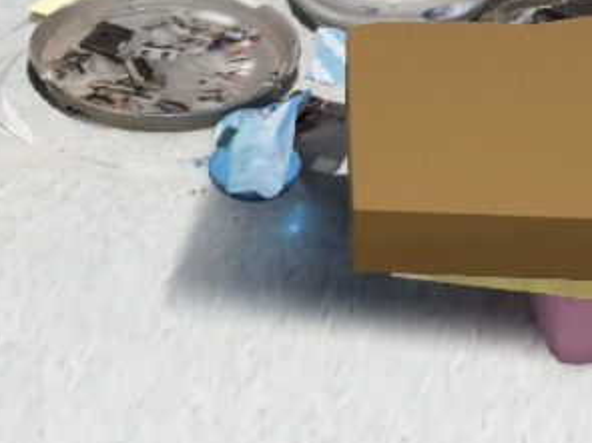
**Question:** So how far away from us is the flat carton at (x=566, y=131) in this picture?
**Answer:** Roughly 3.87 m.

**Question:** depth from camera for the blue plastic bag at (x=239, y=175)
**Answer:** Looks like 4.13 m.

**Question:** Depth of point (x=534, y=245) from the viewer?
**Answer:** Maybe 3.78 m.

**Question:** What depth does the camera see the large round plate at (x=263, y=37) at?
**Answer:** 4.39 m, roughly.

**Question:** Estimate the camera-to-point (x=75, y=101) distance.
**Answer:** It's about 4.25 m away.

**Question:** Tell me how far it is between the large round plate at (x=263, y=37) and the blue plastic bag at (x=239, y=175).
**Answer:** Estimated: 0.29 m.

